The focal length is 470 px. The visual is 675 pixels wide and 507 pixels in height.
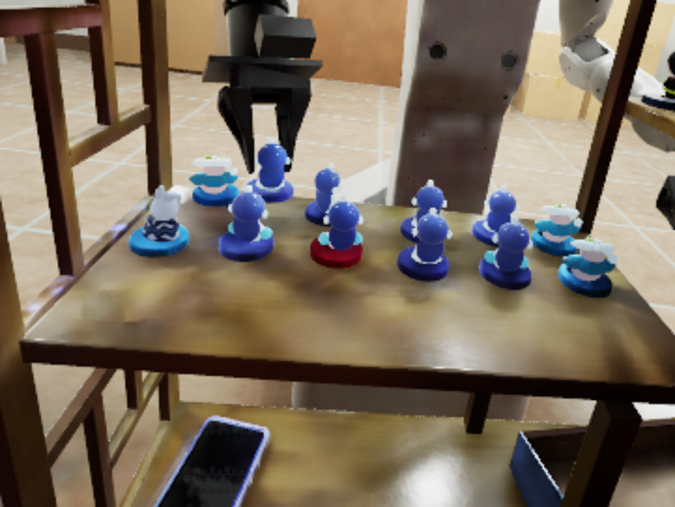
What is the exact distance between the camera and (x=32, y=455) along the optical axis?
37.7cm

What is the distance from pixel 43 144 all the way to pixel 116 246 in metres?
0.111

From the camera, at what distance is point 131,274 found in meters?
0.386

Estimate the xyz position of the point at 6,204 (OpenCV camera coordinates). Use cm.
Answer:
(-113.9, -21.9, 183.2)

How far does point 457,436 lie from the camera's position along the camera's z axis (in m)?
0.654

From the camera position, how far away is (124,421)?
53.7 centimetres

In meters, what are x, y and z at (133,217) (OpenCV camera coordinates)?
(-0.177, -0.043, 0.457)

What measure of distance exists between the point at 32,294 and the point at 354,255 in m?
1.311

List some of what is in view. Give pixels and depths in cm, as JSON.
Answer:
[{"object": "figurine", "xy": [264, 186], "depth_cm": 44.8}]

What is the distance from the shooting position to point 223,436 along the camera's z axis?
633mm

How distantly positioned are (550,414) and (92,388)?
40.85 inches

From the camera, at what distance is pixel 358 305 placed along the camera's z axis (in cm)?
36.8

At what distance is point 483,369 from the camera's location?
32.2 centimetres

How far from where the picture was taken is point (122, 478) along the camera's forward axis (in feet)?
3.361
